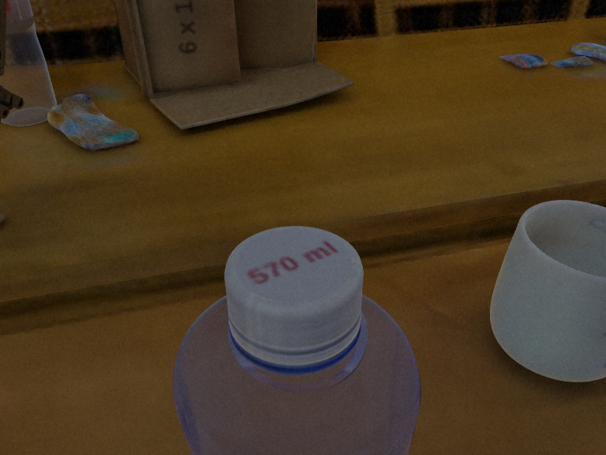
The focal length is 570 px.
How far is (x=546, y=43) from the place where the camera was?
2.739 feet

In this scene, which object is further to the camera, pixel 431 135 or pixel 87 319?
pixel 431 135

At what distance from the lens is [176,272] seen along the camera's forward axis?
0.458m

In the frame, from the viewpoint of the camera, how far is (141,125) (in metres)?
0.616

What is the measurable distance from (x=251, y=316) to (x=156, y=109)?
0.568 m

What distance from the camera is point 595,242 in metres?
0.403

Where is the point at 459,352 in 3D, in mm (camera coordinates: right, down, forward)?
(115, 92, 423)

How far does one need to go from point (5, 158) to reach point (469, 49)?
613mm

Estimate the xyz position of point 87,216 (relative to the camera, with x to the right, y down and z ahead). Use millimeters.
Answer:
(-177, -9, 474)

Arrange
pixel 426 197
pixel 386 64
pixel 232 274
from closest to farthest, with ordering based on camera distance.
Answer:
pixel 232 274 → pixel 426 197 → pixel 386 64

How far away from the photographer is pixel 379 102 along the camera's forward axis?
2.175 feet

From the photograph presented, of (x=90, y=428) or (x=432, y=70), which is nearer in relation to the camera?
(x=90, y=428)

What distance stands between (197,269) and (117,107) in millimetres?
291

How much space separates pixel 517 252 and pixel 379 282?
0.145 m

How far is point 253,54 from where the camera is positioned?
720 mm

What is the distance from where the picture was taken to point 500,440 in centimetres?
36.3

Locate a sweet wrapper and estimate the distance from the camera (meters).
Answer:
(519, 62), 0.747 meters

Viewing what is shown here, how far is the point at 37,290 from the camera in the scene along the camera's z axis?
0.419 meters
